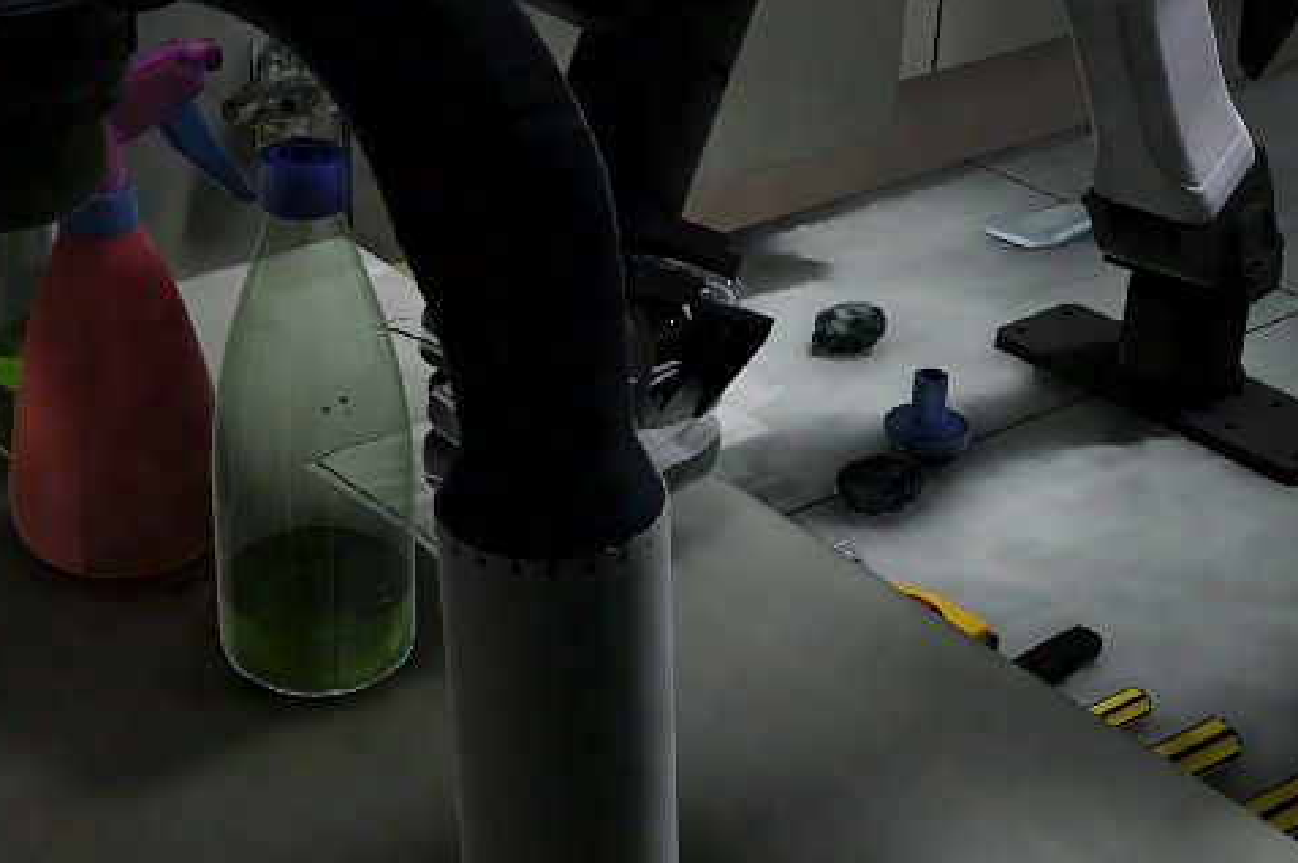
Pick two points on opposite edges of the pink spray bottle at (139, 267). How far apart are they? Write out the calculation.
Real span ≈ 20.3 cm
Edges: (100, 577), (169, 40)
Span in the image = √((169 - 100)² + (577 - 40)²) = 541 px
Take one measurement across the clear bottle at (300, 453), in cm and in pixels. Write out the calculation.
Real span ≈ 6.8 cm
Edges: (212, 453), (412, 453)
Span in the image = 412 - 212 = 200 px
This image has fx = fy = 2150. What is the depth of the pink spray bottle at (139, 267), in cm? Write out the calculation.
Distance = focal length · real span / span in the image = 2150 · 20.3 / 541 = 80.7 cm
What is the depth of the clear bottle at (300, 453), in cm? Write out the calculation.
Distance = focal length · real span / span in the image = 2150 · 6.8 / 200 = 73.1 cm
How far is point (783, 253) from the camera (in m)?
1.364
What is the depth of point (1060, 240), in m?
1.363
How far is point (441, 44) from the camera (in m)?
0.415
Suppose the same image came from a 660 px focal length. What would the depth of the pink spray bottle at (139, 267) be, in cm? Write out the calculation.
Distance = focal length · real span / span in the image = 660 · 20.3 / 541 = 24.8 cm
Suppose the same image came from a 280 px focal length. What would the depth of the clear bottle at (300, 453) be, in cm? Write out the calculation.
Distance = focal length · real span / span in the image = 280 · 6.8 / 200 = 9.5 cm
